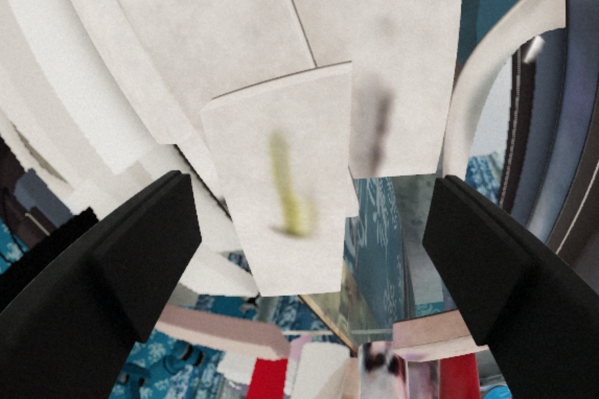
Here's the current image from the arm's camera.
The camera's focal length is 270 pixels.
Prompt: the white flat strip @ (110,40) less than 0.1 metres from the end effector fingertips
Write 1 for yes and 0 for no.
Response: 1

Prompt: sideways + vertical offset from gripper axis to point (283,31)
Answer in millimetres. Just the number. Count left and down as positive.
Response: [7, -49]

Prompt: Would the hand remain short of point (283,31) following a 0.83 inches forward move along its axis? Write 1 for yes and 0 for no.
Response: 0

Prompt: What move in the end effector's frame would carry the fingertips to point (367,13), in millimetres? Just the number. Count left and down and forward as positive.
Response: [-16, -56, 14]

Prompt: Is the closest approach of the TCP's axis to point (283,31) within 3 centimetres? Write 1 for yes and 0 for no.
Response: 0

